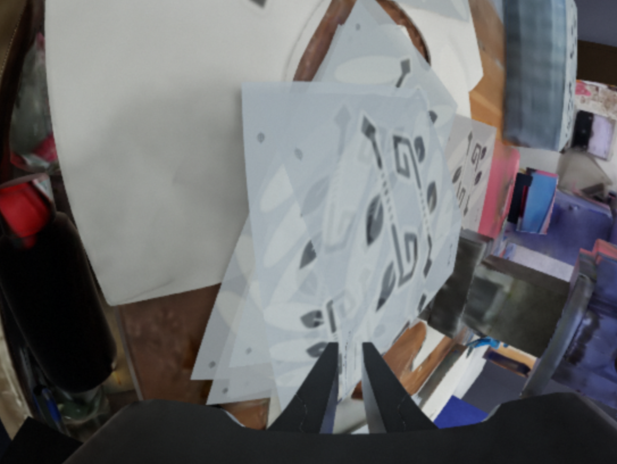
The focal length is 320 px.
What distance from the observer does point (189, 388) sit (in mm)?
147

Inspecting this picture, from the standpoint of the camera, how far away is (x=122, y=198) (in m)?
0.10

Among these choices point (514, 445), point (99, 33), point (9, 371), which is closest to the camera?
point (514, 445)

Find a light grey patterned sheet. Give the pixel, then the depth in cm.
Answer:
(342, 182), 11.5 cm

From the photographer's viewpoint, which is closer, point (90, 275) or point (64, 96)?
point (64, 96)

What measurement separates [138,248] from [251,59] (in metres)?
0.09

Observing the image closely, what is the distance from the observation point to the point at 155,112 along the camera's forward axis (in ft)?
0.33

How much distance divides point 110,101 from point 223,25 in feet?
0.17

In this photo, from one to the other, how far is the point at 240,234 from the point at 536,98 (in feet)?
1.20

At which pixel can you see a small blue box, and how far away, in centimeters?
(536, 190), 41.0 centimeters

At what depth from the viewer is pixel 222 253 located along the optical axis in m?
0.14

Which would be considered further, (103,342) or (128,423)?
(103,342)

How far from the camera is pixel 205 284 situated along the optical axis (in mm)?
135

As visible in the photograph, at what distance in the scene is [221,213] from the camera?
5.14 inches

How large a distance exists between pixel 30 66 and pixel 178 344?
19.3 centimetres

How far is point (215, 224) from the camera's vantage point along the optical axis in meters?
0.13

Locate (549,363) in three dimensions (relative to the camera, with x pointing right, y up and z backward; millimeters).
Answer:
(179, -99, -178)

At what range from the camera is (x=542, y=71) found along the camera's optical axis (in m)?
0.27

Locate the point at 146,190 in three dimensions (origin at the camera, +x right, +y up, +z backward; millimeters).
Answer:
(-59, 15, -106)
